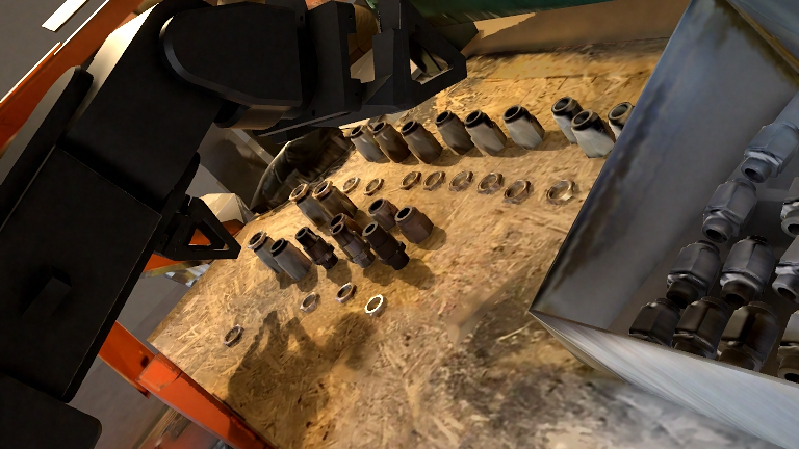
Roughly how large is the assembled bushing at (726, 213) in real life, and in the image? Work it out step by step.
True span ~ 4.7 cm
Endpoints: (711, 240), (747, 179)
Span in the image = sqrt((747 - 711)**2 + (240 - 179)**2) = 71 px
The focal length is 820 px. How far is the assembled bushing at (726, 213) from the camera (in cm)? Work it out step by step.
Depth = focal length * true span / span in the image = 820 * 4.7 / 71 = 54.3 cm
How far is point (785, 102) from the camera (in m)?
0.600
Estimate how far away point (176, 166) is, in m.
0.422
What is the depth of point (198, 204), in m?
0.827
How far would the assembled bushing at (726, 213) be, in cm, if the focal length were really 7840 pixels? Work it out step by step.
Depth = focal length * true span / span in the image = 7840 * 4.7 / 71 = 519.0 cm
